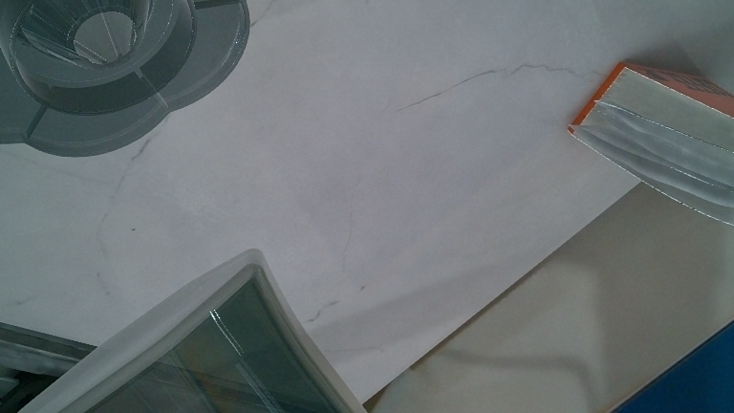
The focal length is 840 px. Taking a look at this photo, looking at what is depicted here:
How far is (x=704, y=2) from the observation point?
54.9 centimetres

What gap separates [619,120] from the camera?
0.554 m

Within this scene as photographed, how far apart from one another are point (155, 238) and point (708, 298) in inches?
19.76

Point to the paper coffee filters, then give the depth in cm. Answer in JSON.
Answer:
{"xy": [685, 143], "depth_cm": 54.9}

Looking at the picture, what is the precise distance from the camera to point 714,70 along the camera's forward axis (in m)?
0.632

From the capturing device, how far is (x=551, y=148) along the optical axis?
587 millimetres

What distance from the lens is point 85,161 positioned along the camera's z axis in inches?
14.44

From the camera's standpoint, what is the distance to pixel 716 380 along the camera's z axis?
0.699 metres

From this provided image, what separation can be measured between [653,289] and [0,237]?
562mm

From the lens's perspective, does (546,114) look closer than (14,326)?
No

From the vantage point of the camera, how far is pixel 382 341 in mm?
678

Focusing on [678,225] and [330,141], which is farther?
[678,225]

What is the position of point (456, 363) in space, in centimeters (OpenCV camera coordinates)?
(8.5, 14.9, 79.6)

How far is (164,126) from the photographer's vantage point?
37.7 cm

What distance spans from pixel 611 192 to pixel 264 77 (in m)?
0.404

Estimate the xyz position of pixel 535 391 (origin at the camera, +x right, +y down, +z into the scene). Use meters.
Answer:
(0.152, 0.167, 0.757)

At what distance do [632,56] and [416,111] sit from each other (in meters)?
0.175
